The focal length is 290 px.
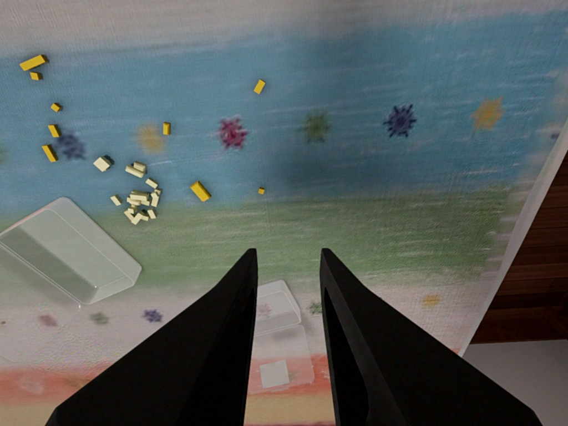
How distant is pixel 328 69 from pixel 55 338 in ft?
1.351

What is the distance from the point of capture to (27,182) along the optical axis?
0.233 metres

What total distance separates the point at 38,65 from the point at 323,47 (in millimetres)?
180

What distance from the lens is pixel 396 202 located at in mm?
245

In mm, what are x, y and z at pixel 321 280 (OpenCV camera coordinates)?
(14, 25, 110)

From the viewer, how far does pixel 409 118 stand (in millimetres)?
207

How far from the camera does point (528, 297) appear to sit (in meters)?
1.423

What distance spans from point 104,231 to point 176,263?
6.8 centimetres

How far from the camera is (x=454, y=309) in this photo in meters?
0.320

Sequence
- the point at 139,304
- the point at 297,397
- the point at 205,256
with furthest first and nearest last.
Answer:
the point at 297,397
the point at 139,304
the point at 205,256

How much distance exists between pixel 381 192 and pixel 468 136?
73mm

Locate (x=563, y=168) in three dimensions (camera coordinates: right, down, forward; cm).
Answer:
(100.0, -15.8, 105.0)

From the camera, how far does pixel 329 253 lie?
0.340 ft

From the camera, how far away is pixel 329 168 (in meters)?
0.228

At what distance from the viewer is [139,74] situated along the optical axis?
19.0cm

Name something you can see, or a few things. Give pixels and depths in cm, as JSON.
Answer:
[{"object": "translucent box", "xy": [89, 267], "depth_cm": 28.1}]

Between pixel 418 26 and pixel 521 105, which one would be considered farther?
pixel 521 105
